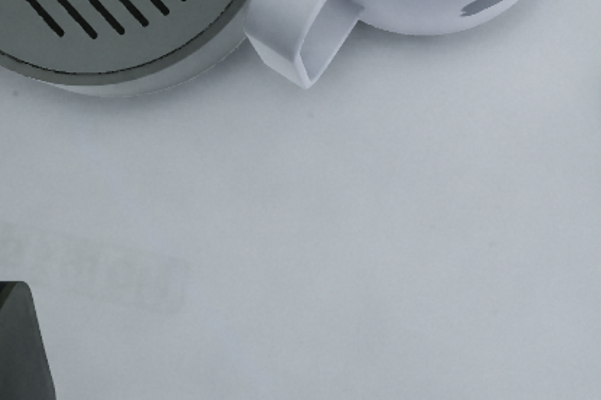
Checking: how far is the surface at (449, 135) from my camera right now? Tell me briefly.

Looks like 249 mm.

Check the distance from my fingertips to the surface at (346, 236). Answer in a sentence.

Distance is 144 mm.

fingers to the surface at (133, 28) how far
Tell me briefly.

145 mm away.

Sideways, where's the surface at (449, 135) compared to the fingertips? Answer in a sentence.

That's 23 mm to the right.

